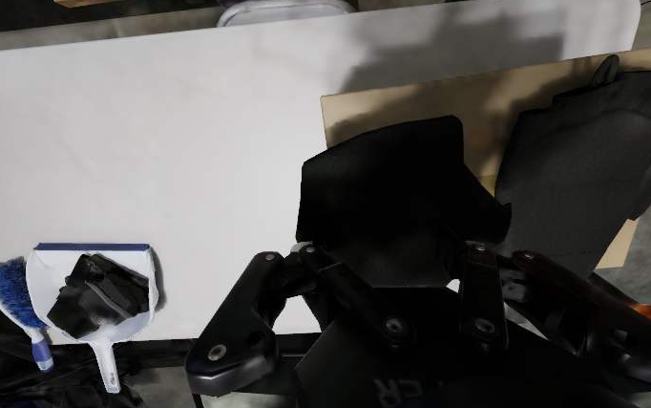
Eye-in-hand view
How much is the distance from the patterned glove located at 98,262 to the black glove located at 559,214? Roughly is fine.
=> 0.71 meters
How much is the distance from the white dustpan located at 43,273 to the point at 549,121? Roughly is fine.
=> 0.83 meters
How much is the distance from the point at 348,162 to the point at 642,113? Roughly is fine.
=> 0.21 meters
